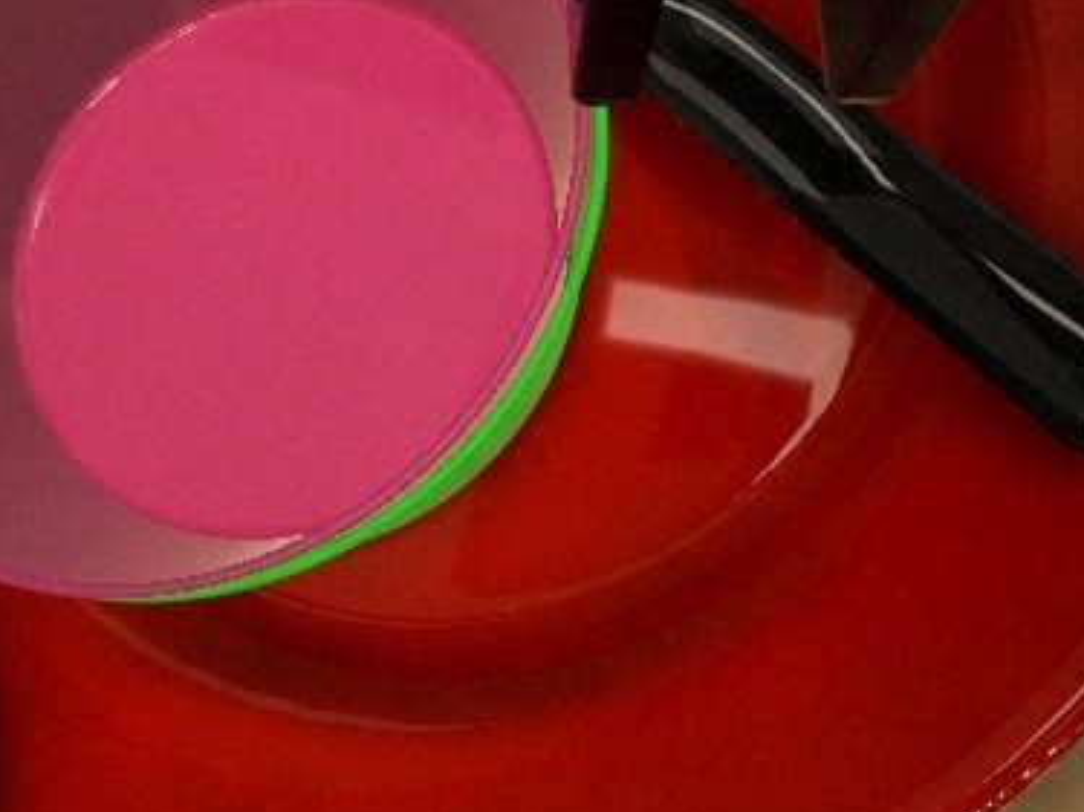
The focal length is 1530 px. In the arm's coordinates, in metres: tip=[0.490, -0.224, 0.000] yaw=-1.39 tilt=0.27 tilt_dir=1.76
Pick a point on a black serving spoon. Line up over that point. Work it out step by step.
Black serving spoon: pixel (1079, 325)
Spot straight below the gripper: (769, 238)
Offset right in the picture ≈ 0.039 m
Offset up in the picture ≈ -0.024 m
Picture right, in the arm's axes = (cos(yaw), sin(yaw)) = (cos(-1.39), sin(-1.39)) = (0.180, -0.984)
Picture up, in the arm's axes = (-sin(yaw), cos(yaw)) = (0.984, 0.180)
Move = offset right × picture right + offset up × picture up = 0.039 × (0.180, -0.984) + (-0.024) × (0.984, 0.180) = (-0.017, -0.043) m
New position = tip + move = (0.490, -0.224) + (-0.017, -0.043) = (0.473, -0.267) m
Distance to move = √((-0.017)² + (-0.043)²) = 0.046 m
Lined up before the move (within 0.02 m)? 0.046 ≥ 0.02, so no
